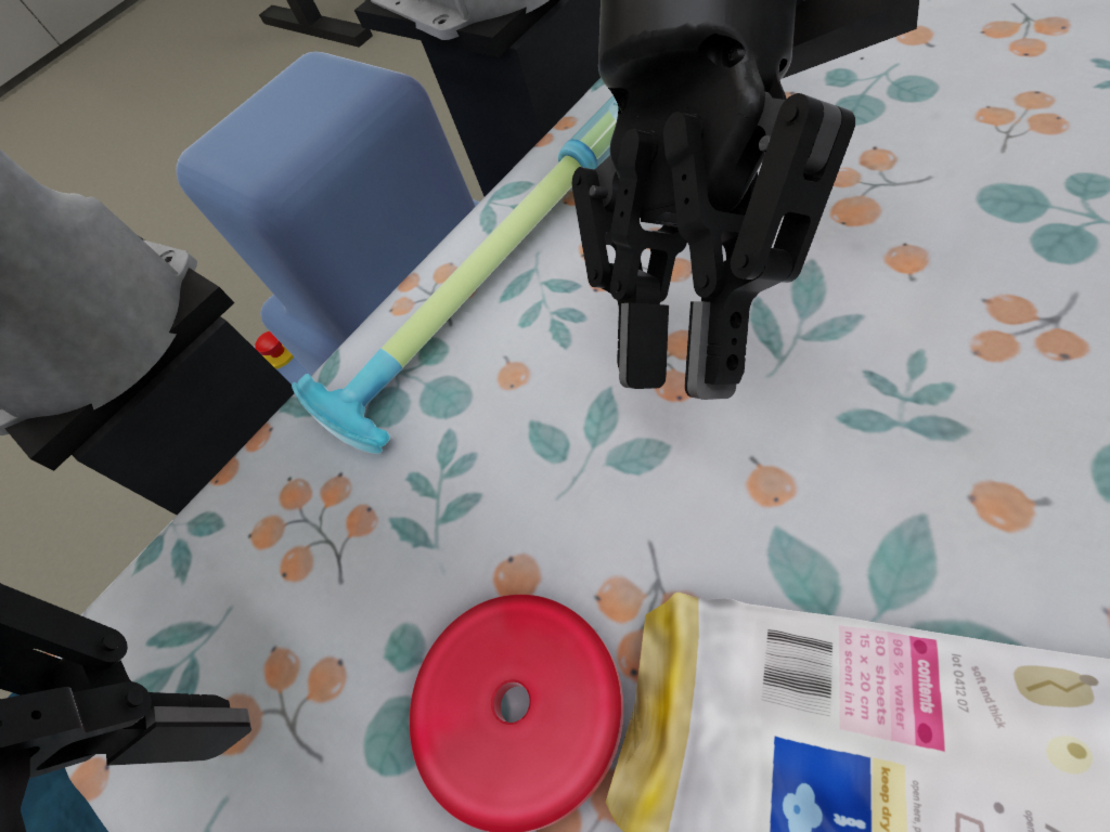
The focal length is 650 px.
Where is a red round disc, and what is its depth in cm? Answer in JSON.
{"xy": [572, 741], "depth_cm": 27.4}
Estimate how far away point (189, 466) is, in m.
0.52
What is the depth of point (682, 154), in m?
0.24
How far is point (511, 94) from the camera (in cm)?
65.8
